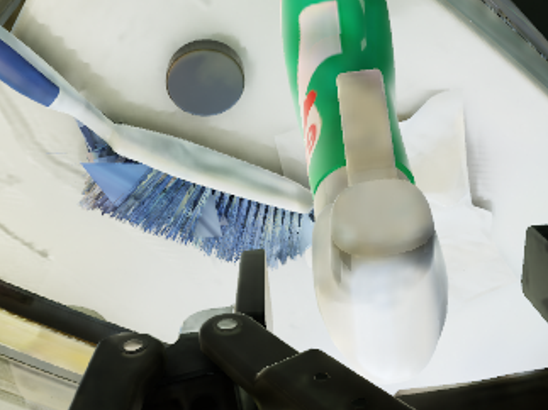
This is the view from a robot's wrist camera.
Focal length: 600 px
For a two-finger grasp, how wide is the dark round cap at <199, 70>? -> about 4.9cm
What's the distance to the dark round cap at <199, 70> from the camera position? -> about 36.6cm
